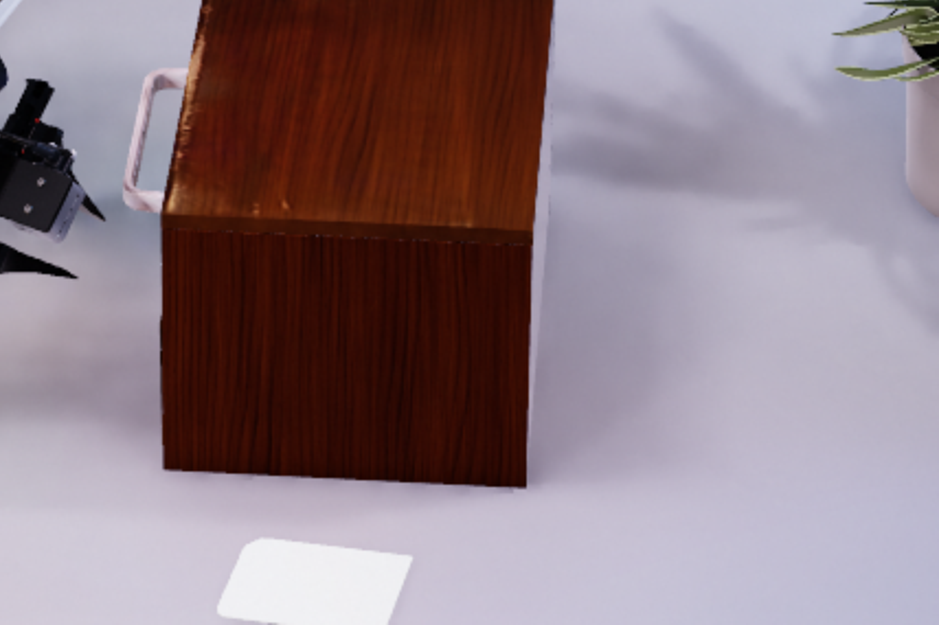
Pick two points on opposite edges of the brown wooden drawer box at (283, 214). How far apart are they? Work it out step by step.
Actual size ≈ 28.6 cm
Edges: (134, 209), (548, 225)
Apparent size = √((548 − 134)² + (225 − 209)²) = 414 px
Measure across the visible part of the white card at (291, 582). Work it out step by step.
Actual size ≈ 11.3 cm
Edges: (230, 575), (396, 596)
Apparent size = √((396 − 230)² + (596 − 575)²) = 167 px
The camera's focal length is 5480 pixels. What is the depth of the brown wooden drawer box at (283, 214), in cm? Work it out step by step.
Depth = focal length × actual size / apparent size = 5480 × 28.6 / 414 = 378.6 cm
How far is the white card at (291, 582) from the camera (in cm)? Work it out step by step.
Depth = focal length × actual size / apparent size = 5480 × 11.3 / 167 = 370.8 cm
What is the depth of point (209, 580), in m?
3.681
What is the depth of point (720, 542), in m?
3.704
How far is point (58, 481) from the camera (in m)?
3.781
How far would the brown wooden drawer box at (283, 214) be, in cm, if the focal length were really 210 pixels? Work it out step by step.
Depth = focal length × actual size / apparent size = 210 × 28.6 / 414 = 14.5 cm
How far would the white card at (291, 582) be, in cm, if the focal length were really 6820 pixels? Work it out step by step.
Depth = focal length × actual size / apparent size = 6820 × 11.3 / 167 = 461.5 cm
